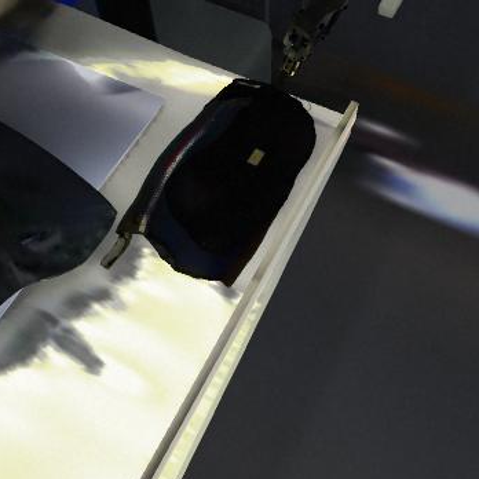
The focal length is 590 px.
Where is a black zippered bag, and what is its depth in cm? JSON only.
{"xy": [258, 163], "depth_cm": 79.8}
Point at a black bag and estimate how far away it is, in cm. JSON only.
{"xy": [174, 251], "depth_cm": 74.5}
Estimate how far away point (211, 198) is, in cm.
77.0
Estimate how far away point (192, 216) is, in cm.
76.1
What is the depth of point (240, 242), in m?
0.756
